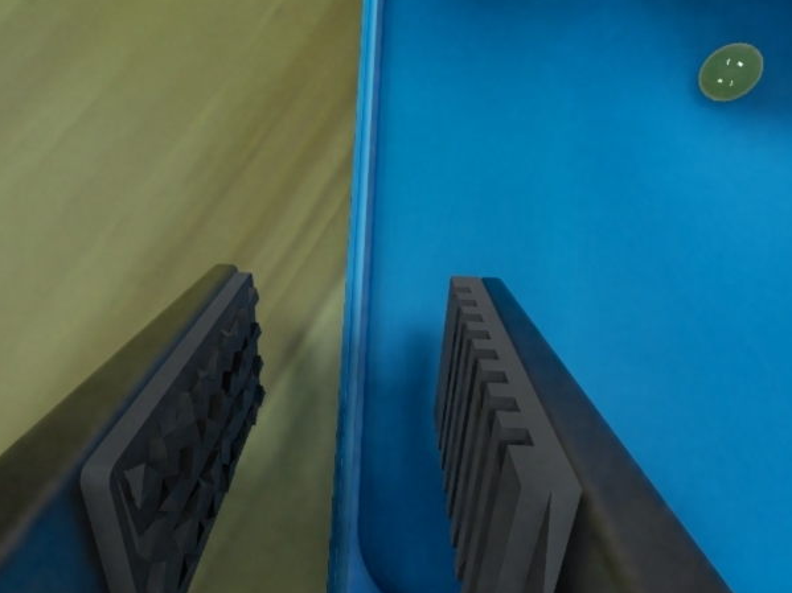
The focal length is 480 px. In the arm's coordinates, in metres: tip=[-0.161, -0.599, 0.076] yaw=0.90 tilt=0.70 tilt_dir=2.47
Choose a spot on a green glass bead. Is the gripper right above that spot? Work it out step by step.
Green glass bead: pixel (727, 78)
Spot straight below the gripper: (360, 380)
Gap right in the picture ≈ 0.095 m
Gap up in the picture ≈ 0.084 m
Picture right, in the arm's axes = (cos(yaw), sin(yaw)) = (cos(0.90), sin(0.90)) = (0.622, 0.783)
Picture up, in the arm's axes = (-sin(yaw), cos(yaw)) = (-0.783, 0.622)
Move = gap right · picture right + gap up · picture up = 0.095 · (0.622, 0.783) + 0.084 · (-0.783, 0.622) = (-0.007, 0.127) m
New position = tip + move = (-0.161, -0.599) + (-0.007, 0.127) = (-0.168, -0.472) m
Length of the move = √((-0.007)² + 0.127²) = 0.127 m
Lined up (within 0.02 m)? 0.127 ≥ 0.02, so no
